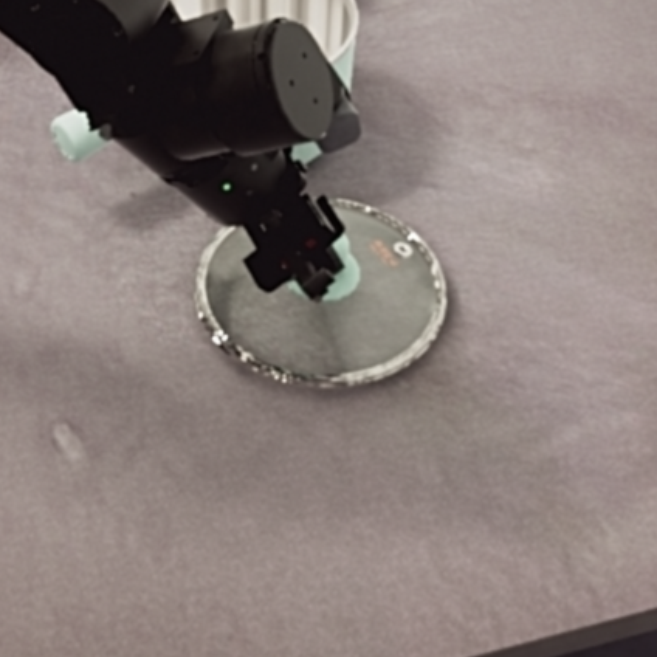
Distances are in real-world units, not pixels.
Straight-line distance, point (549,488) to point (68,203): 0.386 meters.
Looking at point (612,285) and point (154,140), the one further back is point (612,285).
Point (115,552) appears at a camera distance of 0.764 meters.
